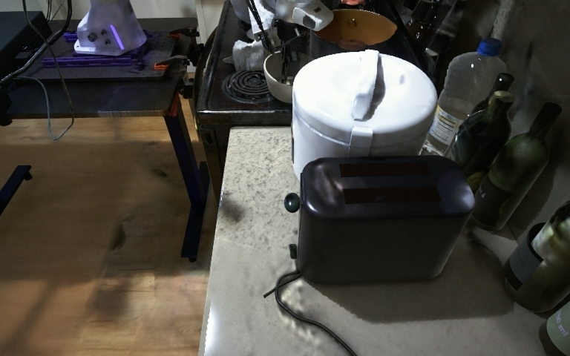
Quick one: the spot at <430, 294> or the black toaster at pixel <377, 222>, which is farther out from the camera?
My answer is the spot at <430, 294>.
Which is farther out, the cable at pixel <20, 71> or the white rice cooker at pixel <401, 107>?
My answer is the cable.
Judging by depth only, is the spot at <86, 20> nearer to the viewer than the spot at <188, 14>?
yes
Next, the distance between the spot at <183, 58> and the black toaster at pixel <377, 222>. (Unit: inches)
Estimated: 33.7 inches.
